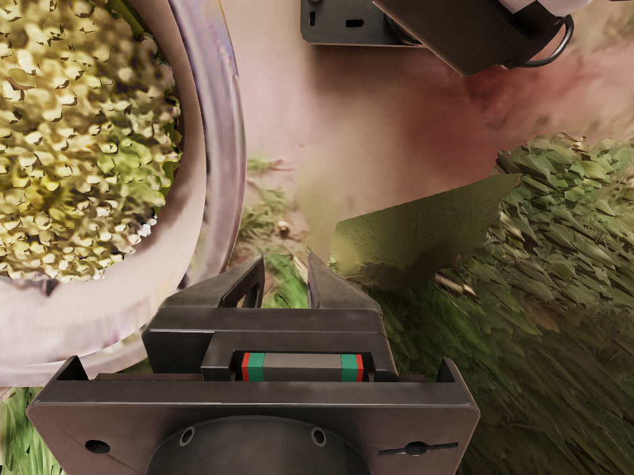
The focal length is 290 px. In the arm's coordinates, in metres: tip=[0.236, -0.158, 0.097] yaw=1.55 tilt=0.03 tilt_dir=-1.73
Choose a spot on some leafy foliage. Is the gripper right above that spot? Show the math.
Leafy foliage: pixel (612, 470)
Where the gripper would land: (300, 172)
Error right in the image ~ 0.337 m
Error up in the image ~ -0.281 m
Image right, in the arm's axes = (cos(yaw), sin(yaw)) = (cos(1.55), sin(1.55)) = (0.021, 1.000)
Image up, in the arm's axes = (-sin(yaw), cos(yaw)) = (-1.000, 0.021)
Move = error right * image right + error up * image up = 0.337 * (0.021, 1.000) + (-0.281) * (-1.000, 0.021) = (0.288, 0.331) m
New position = tip + move = (0.236, -0.158) + (0.288, 0.331) = (0.524, 0.173) m
Distance to move = sqrt(0.288**2 + 0.331**2) = 0.439 m
Lined up (within 0.02 m)? 0.439 >= 0.02, so no
